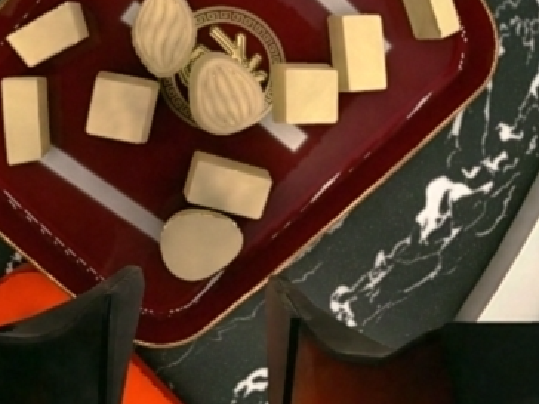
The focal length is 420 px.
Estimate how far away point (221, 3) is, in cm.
15.7
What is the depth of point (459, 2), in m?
0.158
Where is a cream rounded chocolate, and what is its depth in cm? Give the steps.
Location: (182, 241)
Edge pixels: (170, 269), (224, 216)
Apparent size = √((224 - 170)² + (269 - 216)²) = 76 px
Real size ≈ 3.4 cm
Depth = focal length · real size / apparent size = 420 · 3.4 / 76 = 18.8 cm
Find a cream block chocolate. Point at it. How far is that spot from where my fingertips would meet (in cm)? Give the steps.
Where the fingertips would meet: pixel (206, 264), depth ≈ 14.4 cm
Cream block chocolate: pixel (213, 182), depth ≈ 17.5 cm
Forward = object depth - fingertip depth = 17.5 - 14.4 = 3.1 cm
Right of the fingertips ≈ 0.2 cm
Down from the fingertips ≈ -3.3 cm
Straight-line distance = √(forward² + right² + down²) = √(3.1² + 0.2² + (-3.3)²) = 4.5 cm
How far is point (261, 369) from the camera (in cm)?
24.4
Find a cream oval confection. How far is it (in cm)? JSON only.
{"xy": [169, 28], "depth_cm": 14.6}
